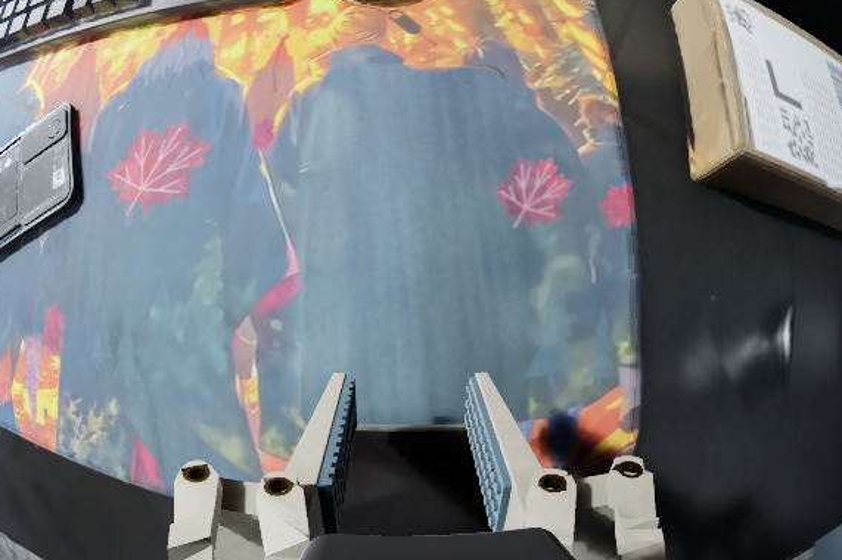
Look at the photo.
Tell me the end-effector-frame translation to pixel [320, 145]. Left 0.041 meters; up 0.088 meters; forward 0.068 meters
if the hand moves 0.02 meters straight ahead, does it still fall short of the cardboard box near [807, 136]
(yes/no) Yes
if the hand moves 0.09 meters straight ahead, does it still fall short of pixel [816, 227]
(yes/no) No
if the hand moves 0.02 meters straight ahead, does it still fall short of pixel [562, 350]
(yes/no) Yes
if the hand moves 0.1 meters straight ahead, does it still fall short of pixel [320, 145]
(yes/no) No
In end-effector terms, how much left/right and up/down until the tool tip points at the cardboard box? Right 0.217 meters; up 0.105 meters
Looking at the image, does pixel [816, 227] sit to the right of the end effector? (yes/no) Yes
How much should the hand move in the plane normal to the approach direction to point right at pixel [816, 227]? Right 0.268 meters; up 0.052 meters
